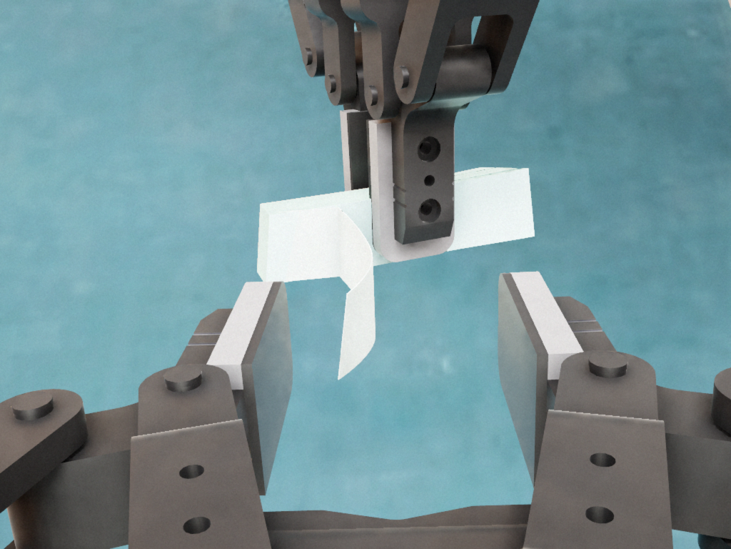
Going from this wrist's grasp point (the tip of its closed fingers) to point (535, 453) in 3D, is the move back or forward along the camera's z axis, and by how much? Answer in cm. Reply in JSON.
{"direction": "back", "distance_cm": 2.9}

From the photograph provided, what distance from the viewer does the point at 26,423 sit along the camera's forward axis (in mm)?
106

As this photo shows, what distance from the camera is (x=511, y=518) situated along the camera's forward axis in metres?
0.086

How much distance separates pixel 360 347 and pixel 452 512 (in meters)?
0.092

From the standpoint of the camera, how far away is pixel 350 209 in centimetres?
22.2

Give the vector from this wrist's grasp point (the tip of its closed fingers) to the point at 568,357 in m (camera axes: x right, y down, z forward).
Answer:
(0.023, 0.000, -0.038)

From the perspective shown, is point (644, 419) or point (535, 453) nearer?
point (644, 419)

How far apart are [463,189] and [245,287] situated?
0.101m

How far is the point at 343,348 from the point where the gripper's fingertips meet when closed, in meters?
0.021

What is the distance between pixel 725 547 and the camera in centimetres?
10.8

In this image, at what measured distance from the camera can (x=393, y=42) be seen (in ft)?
0.654

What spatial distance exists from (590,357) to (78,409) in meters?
0.067

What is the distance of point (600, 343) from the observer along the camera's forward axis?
0.429 feet

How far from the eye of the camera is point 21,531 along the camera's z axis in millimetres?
109

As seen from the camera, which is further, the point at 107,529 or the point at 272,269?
the point at 272,269

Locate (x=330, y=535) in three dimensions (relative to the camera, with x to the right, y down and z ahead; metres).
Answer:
(-0.003, 0.026, 0.084)

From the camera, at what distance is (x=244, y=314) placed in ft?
0.454

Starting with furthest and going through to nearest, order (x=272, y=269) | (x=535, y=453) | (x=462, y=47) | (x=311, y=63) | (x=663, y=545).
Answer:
1. (x=311, y=63)
2. (x=272, y=269)
3. (x=462, y=47)
4. (x=535, y=453)
5. (x=663, y=545)

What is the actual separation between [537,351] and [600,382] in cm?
1.3

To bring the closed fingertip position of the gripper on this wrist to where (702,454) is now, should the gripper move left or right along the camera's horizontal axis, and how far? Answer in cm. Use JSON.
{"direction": "right", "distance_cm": 3.7}

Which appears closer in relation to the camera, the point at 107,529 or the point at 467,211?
the point at 107,529

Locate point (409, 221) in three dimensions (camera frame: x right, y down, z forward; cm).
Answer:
(1.1, -1.3, 21.6)

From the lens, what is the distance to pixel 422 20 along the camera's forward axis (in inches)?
6.99

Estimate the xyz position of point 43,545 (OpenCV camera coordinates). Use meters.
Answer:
(-0.041, 0.035, 0.109)

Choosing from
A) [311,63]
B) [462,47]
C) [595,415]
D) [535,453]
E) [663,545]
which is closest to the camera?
[663,545]

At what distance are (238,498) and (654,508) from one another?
0.038 meters
